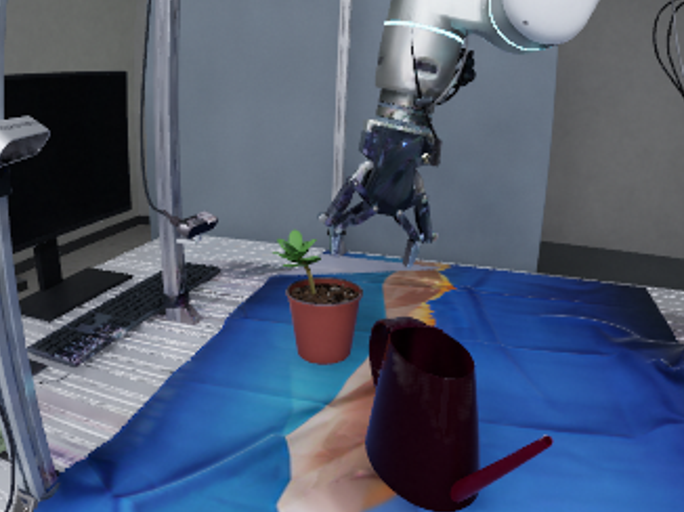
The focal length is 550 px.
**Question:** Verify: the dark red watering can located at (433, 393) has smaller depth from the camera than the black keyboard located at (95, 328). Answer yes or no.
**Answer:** Yes.

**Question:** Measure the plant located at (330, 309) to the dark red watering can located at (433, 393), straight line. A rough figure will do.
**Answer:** Around 0.28 meters.

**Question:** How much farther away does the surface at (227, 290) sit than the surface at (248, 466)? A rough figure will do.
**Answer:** Around 0.52 meters.

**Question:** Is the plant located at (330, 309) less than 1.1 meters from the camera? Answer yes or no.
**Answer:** Yes.

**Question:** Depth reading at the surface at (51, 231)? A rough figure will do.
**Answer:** Around 0.99 meters.

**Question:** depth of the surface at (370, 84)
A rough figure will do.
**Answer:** Around 1.23 meters.

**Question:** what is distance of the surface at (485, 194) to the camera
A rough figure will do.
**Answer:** Around 1.23 meters.

